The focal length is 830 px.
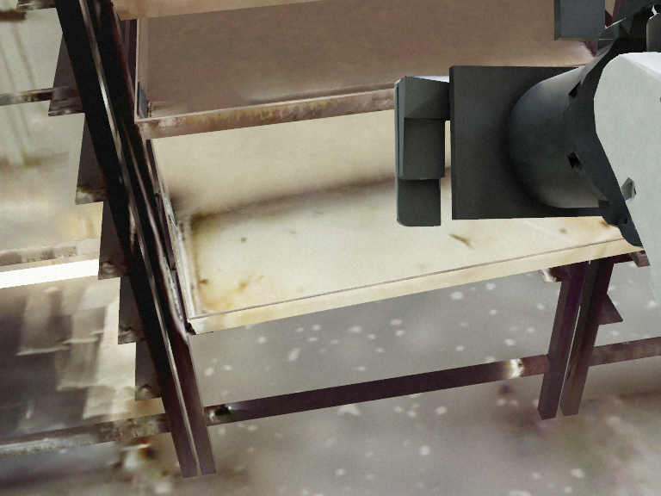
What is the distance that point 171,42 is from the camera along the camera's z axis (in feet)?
2.859

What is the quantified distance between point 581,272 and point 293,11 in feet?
1.508

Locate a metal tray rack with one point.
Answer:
(141, 267)

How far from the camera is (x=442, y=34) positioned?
2.825 ft

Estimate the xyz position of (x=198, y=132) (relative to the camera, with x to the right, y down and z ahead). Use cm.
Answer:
(-11.7, -10.2, 73.7)

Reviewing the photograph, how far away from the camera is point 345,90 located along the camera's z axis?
30.78 inches

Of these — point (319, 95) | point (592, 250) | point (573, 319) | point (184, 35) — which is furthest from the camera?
point (573, 319)

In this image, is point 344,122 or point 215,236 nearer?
point 215,236

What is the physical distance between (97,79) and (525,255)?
1.339 feet

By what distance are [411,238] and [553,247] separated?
12.7 cm

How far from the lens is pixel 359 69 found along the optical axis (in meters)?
0.812

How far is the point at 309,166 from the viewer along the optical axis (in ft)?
2.819

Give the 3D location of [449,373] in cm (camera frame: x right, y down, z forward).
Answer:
(15.9, 16.7, 111.1)

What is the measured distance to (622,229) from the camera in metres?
0.291

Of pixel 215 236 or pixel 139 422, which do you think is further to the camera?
pixel 139 422

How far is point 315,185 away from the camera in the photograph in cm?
83.4

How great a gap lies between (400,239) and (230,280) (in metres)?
0.160

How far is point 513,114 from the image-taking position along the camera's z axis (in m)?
0.353
